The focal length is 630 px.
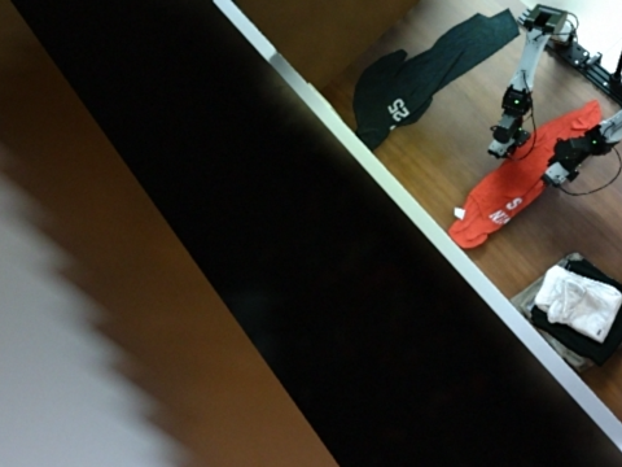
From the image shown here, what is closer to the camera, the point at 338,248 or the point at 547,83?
the point at 547,83

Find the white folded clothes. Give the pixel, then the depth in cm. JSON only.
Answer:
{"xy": [581, 295], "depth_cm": 194.3}

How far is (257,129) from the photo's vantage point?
345.1cm

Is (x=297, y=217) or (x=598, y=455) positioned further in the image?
(x=297, y=217)

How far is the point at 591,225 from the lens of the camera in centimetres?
204.3

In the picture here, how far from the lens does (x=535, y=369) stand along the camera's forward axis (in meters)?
2.701

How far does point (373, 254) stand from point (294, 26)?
1.292m

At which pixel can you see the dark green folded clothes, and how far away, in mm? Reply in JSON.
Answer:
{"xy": [614, 339], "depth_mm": 1901}

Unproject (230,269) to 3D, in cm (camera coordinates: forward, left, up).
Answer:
(332.5, 42.6, -18.8)

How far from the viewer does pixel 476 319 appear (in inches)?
111.52

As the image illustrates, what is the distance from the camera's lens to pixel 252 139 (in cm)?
344.8

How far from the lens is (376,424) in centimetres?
289.0

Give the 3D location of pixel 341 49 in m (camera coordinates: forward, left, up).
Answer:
(2.378, -0.116, 0.696)

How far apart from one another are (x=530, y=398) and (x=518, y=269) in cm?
87.3

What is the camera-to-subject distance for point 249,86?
352.8cm

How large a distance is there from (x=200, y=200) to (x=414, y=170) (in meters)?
1.542

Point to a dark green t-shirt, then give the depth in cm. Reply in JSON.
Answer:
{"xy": [401, 100], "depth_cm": 237.0}

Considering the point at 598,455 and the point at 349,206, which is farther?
the point at 349,206

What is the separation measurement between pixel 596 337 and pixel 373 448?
1318 millimetres

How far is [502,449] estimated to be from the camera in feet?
8.795
